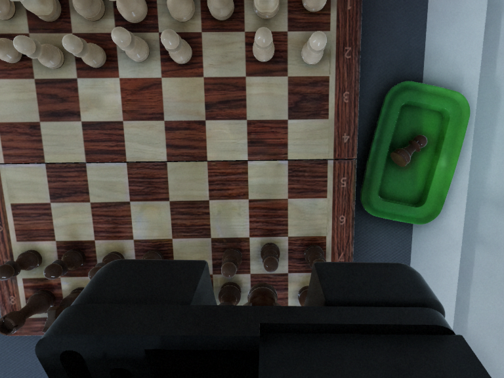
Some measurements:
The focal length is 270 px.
[request] distance from fingertips to the dark brown rook seen at (44, 296)? Report lengths in cm.
[reply] 18
[request] How far left or right of the fingertips is the green plastic tray seen at (423, 104)? Report lengths in cm. Positive means right.
[reply] 13
[request] how do i move the hand so it points straight at the white pawn seen at (81, 48), left/right and up/down
Report lengths in cm. Use signs: + is right and up.
[reply] -11, 13
[request] How far ahead along the tool axis is the white pawn seen at (81, 48) from the TCP? Report lengths in cm.
[reply] 8
[request] how far till the fingertips are even with the green plastic tray seen at (423, 104)
Report lengths in cm.
[reply] 12
